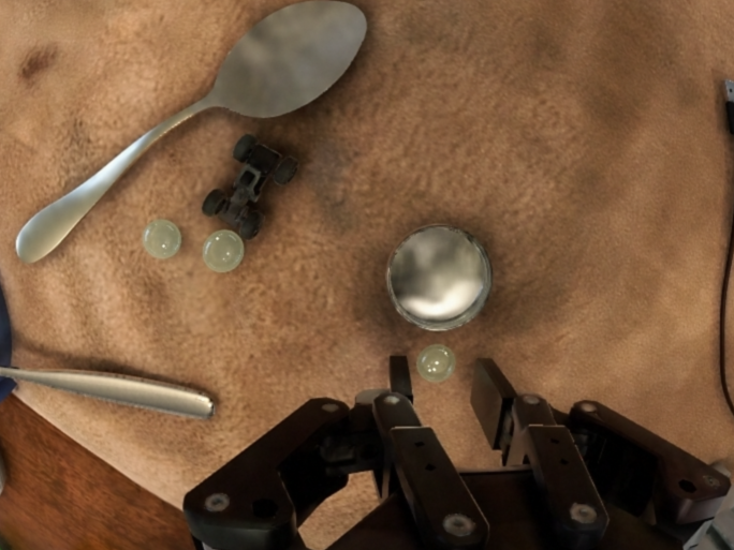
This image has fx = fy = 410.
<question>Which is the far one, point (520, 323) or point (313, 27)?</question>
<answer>Point (520, 323)</answer>
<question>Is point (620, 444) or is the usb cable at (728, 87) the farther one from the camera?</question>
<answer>The usb cable at (728, 87)</answer>
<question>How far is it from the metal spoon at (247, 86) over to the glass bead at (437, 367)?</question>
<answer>14.2 cm</answer>
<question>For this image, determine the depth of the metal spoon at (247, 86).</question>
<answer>15.5 cm</answer>
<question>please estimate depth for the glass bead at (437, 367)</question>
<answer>16.7 cm</answer>
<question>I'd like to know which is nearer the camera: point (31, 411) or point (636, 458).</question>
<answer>Point (636, 458)</answer>
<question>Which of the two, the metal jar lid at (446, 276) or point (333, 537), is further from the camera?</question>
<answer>Point (333, 537)</answer>
